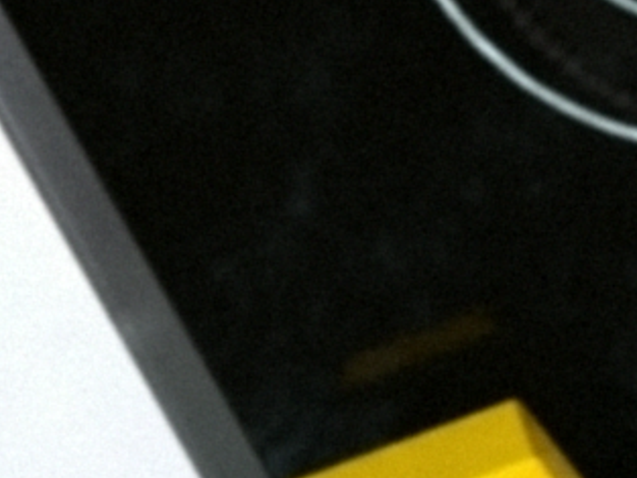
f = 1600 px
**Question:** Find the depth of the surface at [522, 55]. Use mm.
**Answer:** About 199mm.

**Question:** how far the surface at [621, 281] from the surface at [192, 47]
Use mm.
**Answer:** About 61mm.

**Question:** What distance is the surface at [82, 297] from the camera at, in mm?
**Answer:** About 209mm.

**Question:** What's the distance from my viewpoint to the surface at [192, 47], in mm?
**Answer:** About 202mm.

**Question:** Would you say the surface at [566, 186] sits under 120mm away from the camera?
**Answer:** No.

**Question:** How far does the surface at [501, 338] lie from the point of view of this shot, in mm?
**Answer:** About 201mm.

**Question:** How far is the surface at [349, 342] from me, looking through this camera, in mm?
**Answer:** About 202mm.

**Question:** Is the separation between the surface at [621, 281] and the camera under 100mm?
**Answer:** No.

